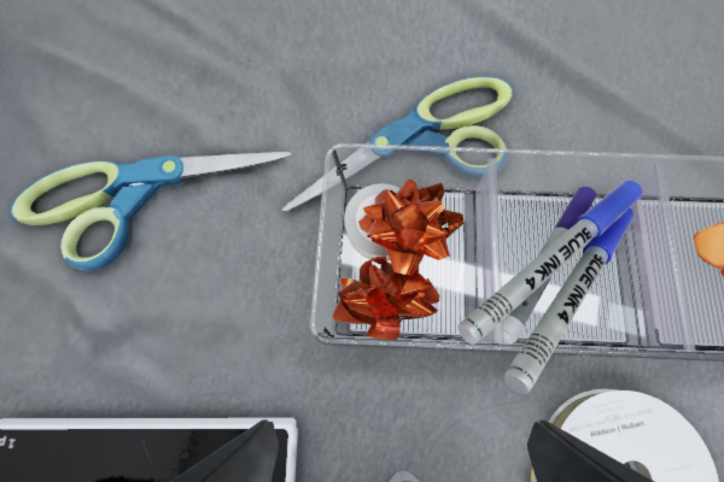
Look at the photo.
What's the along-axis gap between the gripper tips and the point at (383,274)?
0.154 meters
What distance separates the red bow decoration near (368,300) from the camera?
0.250 meters
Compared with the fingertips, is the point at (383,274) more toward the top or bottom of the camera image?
top
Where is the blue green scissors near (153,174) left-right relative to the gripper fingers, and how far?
left by 0.182 meters
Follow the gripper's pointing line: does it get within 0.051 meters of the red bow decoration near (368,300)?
no
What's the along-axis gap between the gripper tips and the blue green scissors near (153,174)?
0.229 meters
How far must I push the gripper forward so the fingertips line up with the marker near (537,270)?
0.134 meters
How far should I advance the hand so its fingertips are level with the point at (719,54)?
0.327 meters
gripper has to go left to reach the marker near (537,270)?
no
